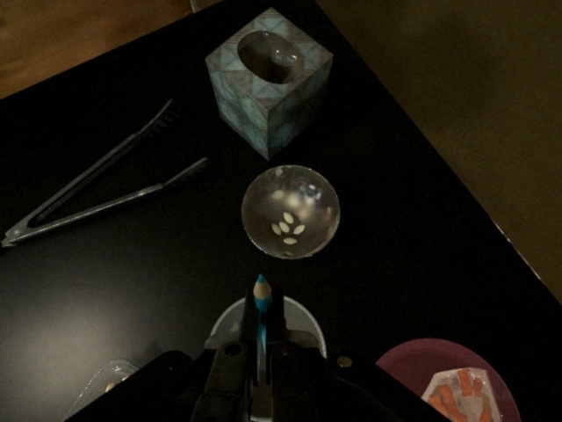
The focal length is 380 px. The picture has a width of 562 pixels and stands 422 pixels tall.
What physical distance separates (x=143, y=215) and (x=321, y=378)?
1.495 feet

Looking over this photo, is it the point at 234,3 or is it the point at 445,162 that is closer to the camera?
the point at 445,162

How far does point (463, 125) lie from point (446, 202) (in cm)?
11.0

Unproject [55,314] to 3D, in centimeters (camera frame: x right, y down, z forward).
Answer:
(-29.0, 13.3, 48.3)

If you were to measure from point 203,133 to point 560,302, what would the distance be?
1.775 feet

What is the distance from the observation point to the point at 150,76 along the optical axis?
23.63 inches

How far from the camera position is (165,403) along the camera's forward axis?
0.120 metres

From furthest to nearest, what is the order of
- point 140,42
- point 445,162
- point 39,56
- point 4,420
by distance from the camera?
point 39,56, point 140,42, point 445,162, point 4,420

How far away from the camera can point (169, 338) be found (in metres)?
0.474

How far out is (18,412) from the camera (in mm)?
447

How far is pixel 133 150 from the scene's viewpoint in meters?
0.558

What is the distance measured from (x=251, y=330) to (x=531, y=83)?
38.4 cm

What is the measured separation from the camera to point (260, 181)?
0.490 meters

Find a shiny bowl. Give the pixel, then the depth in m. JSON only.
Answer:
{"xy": [284, 195], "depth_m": 0.520}

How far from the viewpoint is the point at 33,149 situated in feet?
1.834

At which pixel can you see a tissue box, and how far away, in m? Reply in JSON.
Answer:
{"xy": [268, 89], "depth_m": 0.437}

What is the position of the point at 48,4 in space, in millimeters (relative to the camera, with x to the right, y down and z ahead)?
(-963, -854, 1555)

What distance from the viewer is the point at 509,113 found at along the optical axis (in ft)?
1.345

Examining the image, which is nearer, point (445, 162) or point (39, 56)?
point (445, 162)
